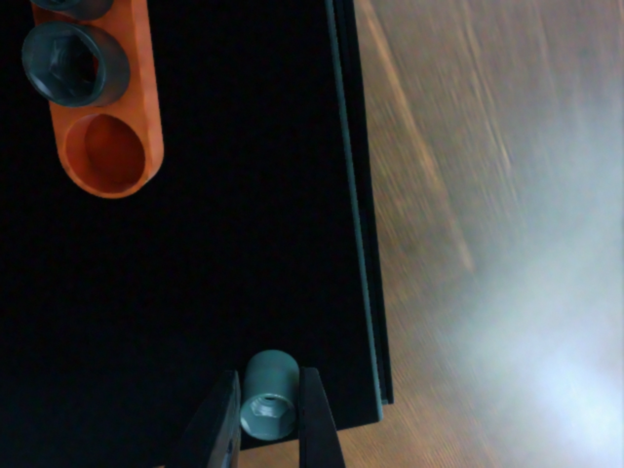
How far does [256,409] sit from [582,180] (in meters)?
0.200

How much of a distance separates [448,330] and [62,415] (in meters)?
0.195

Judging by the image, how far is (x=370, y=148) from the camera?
19.3cm

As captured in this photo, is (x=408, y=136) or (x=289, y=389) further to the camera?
(x=408, y=136)

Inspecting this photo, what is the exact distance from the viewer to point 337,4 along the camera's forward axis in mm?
98

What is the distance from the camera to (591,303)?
0.241 meters

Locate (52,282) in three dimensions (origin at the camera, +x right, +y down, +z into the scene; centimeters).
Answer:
(-7.3, 1.4, 11.3)

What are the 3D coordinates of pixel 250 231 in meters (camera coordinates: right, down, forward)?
(-0.017, -0.001, 0.112)

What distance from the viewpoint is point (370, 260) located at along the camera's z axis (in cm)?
12.6

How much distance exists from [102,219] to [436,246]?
165mm

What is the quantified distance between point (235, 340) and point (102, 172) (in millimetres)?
63

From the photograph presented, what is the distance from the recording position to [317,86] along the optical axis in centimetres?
10.0

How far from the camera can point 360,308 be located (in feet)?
0.413

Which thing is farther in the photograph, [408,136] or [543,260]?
[543,260]

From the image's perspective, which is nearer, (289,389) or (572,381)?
(289,389)

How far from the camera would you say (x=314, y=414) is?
0.088 meters

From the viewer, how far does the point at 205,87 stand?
0.097 metres

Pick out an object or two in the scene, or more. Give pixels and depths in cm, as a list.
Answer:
- largest socket [265,409]: 11.3 cm
